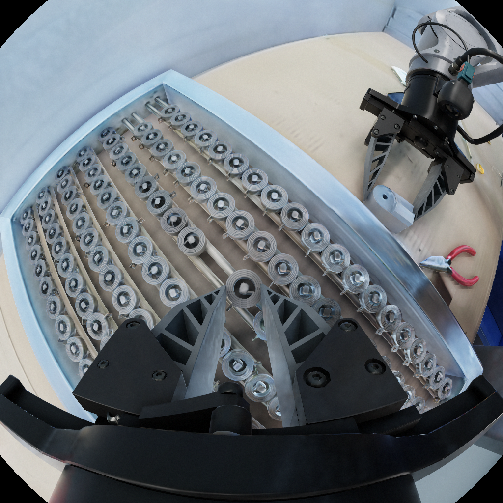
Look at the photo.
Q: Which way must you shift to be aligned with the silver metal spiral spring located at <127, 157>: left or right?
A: Left.
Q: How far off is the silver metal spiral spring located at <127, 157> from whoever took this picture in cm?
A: 17.9 centimetres.
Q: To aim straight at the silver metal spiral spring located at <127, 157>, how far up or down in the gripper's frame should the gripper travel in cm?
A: 9.6 centimetres up.
